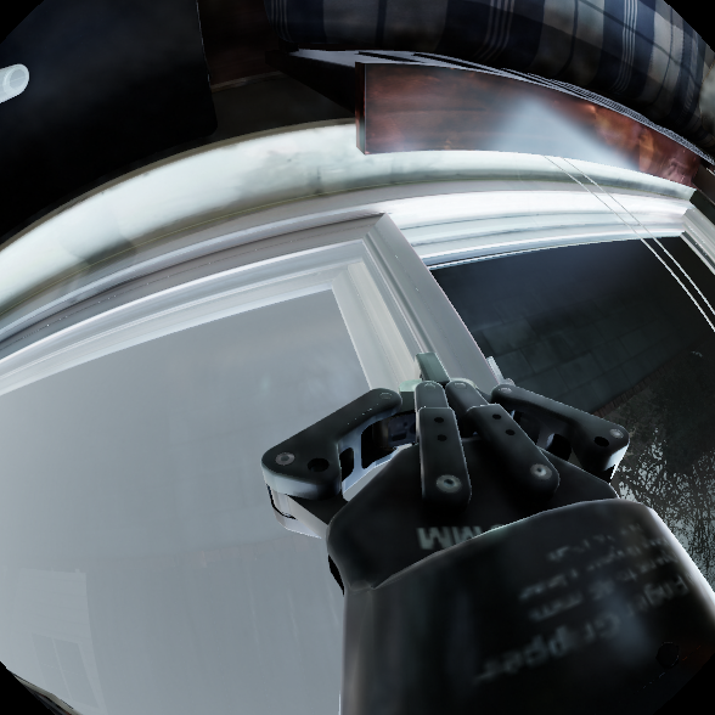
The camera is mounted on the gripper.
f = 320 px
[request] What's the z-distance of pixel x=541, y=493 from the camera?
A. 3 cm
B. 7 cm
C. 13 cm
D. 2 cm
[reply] B
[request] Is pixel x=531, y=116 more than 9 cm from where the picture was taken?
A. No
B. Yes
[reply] B
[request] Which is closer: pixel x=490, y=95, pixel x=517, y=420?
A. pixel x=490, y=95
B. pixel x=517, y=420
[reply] B
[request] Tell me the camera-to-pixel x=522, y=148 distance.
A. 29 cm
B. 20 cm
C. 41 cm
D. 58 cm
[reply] B
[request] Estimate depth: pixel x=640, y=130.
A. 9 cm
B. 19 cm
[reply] B
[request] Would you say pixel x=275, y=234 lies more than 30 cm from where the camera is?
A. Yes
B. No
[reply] B
